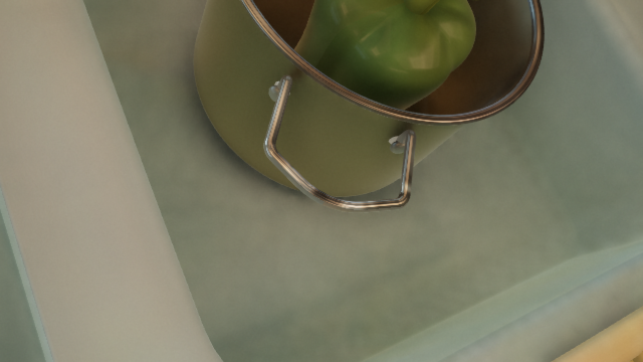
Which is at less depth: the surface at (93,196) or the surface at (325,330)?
surface at (93,196)
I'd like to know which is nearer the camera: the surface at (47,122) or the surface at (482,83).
surface at (47,122)
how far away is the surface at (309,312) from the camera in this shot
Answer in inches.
7.0
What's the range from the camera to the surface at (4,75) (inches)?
4.4
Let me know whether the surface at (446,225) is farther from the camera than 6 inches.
Yes.
